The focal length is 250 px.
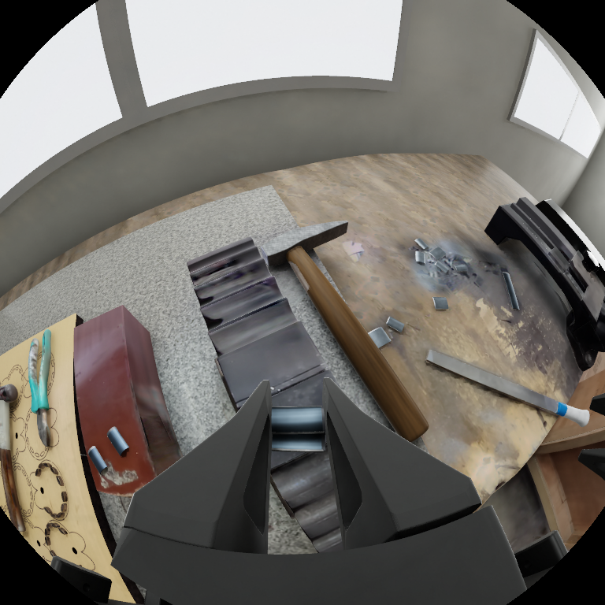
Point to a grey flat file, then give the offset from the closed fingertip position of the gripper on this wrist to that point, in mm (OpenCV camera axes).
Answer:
(531, 399), offset (335, 102, 132)

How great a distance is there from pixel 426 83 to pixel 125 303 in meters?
0.989

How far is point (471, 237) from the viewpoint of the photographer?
41.5cm

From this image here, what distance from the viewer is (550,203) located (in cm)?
32.1

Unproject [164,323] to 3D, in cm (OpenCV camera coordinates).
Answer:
(-17.4, 2.6, 28.4)

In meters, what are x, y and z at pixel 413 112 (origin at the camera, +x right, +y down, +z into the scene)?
(0.369, -0.634, 0.612)

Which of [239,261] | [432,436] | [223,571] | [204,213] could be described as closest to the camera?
[223,571]

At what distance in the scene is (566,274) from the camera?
0.893 feet

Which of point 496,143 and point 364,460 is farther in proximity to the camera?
point 496,143

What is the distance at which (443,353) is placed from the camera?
29.8 centimetres

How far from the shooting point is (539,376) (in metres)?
0.261

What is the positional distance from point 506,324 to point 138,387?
49.9cm

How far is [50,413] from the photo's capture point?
0.186 meters

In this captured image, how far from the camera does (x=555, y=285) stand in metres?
0.364

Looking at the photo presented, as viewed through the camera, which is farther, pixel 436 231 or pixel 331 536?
pixel 436 231

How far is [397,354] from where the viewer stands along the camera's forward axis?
298 mm

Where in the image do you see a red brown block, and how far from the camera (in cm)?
(113, 358), 18.9 cm

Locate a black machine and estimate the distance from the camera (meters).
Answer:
(543, 232), 0.319 meters

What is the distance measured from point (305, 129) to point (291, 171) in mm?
175

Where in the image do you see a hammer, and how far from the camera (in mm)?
(323, 298), 275 mm

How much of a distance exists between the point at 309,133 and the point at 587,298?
0.739m
